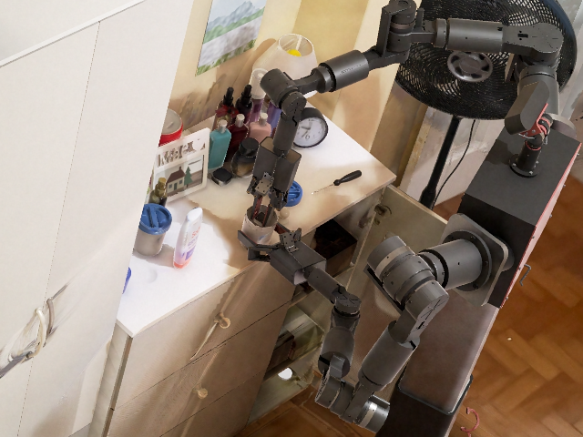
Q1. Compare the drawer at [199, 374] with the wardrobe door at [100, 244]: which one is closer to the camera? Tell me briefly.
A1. Going with the wardrobe door.

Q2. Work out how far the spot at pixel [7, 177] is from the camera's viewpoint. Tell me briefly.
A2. Approximately 12 ft.

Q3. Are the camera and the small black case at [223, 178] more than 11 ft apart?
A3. yes

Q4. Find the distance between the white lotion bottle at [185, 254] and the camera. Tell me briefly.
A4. Close to 14 ft.

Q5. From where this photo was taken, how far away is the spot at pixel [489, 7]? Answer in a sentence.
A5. It's roughly 16 ft from the lens.

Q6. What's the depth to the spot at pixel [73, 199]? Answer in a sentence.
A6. I'd say 12 ft.

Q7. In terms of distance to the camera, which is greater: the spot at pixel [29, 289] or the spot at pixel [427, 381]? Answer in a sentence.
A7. The spot at pixel [427, 381] is farther.

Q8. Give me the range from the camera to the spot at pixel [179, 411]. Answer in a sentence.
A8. It's 16 ft away.

